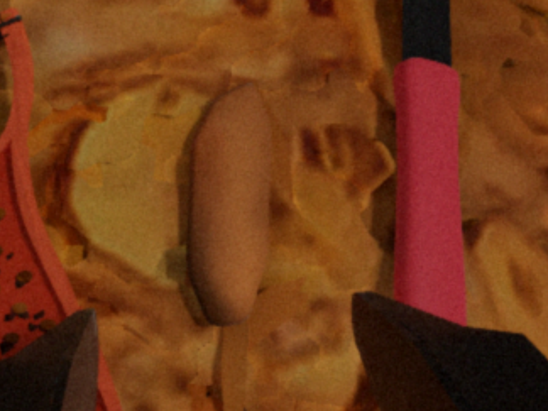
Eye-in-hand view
Estimate the carrot offcut at 234,144's real width, not how big it looks in the image.
19 millimetres.
Report the longest visible dimension of the carrot offcut at 234,144.
1. 55 millimetres
2. 202 millimetres
3. 105 millimetres
1
Work out how far the carrot offcut at 234,144 is from the camera's viewpoint.
1. 864 millimetres
2. 426 millimetres
3. 210 millimetres
4. 103 millimetres
3
Judging from the image, how far is the carrot offcut at 234,144 from the small knife at 435,271?
1. 58 millimetres
2. 34 millimetres
1
